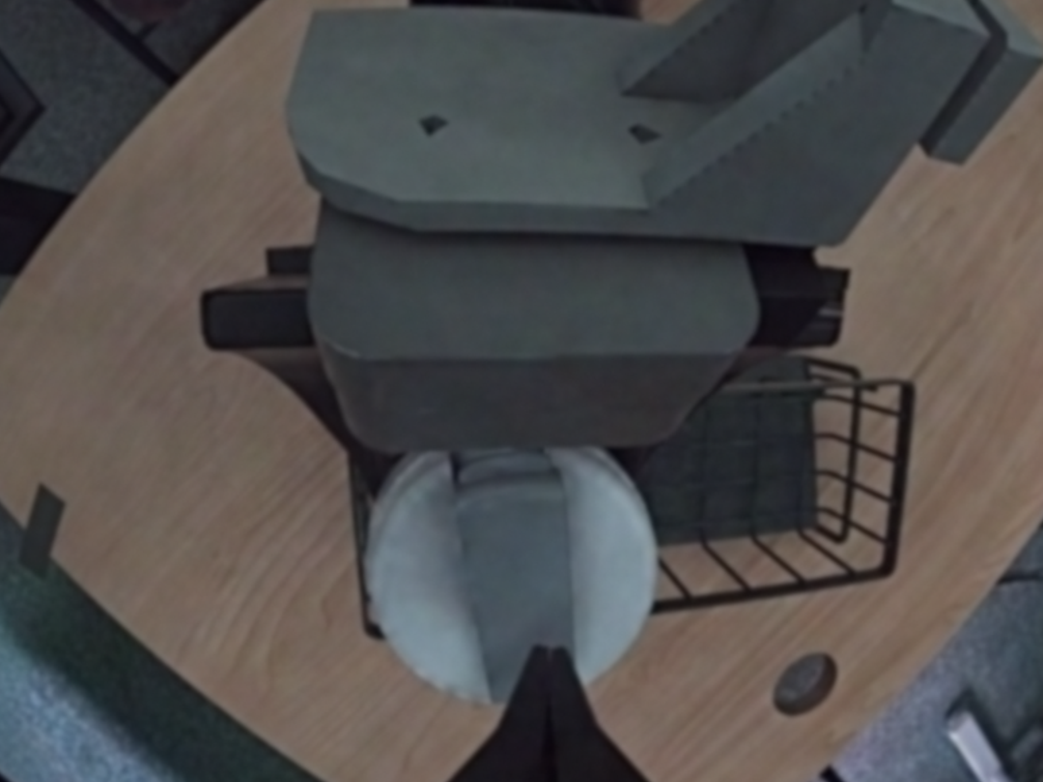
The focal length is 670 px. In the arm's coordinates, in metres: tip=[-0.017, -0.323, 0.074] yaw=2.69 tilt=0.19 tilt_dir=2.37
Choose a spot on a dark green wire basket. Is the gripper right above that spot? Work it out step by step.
Dark green wire basket: pixel (730, 452)
Spot straight below the gripper: (518, 604)
Gap right in the picture: about 0.126 m
Gap up in the picture: about -0.003 m
Picture right, in the arm's axes = (cos(yaw), sin(yaw)) = (cos(2.69), sin(2.69)) = (-0.900, 0.436)
Picture up, in the arm's axes = (-sin(yaw), cos(yaw)) = (-0.436, -0.900)
Move = gap right * picture right + gap up * picture up = 0.126 * (-0.900, 0.436) + (-0.003) * (-0.436, -0.900) = (-0.112, 0.058) m
New position = tip + move = (-0.017, -0.323) + (-0.112, 0.058) = (-0.129, -0.265) m
Length of the move = sqrt((-0.112)^2 + 0.058^2) = 0.126 m
Lined up (within 0.02 m)? 0.126 >= 0.02, so no
